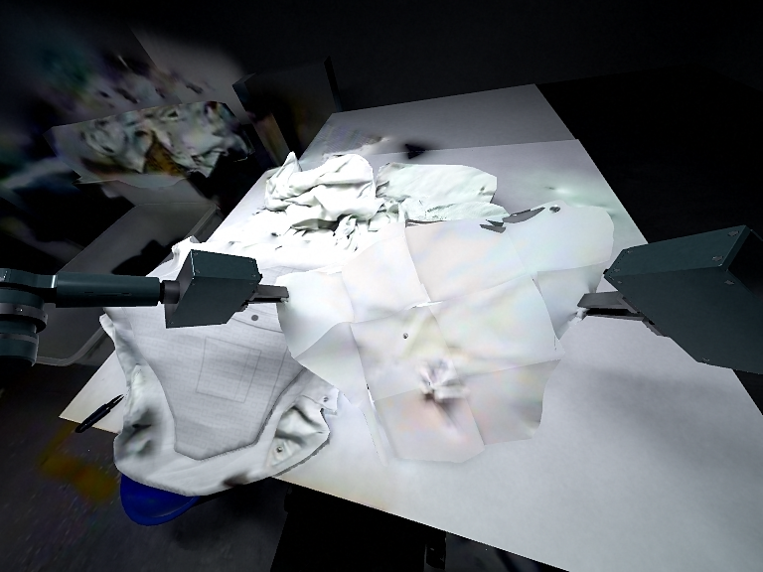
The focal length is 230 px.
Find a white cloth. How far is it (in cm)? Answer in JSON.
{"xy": [453, 385], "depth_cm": 39.6}
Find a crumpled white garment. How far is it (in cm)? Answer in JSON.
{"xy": [323, 209], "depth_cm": 73.2}
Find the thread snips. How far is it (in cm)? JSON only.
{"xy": [112, 403], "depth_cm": 58.6}
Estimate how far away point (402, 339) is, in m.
0.425
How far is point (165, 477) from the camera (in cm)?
45.9
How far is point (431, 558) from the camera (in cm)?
86.2
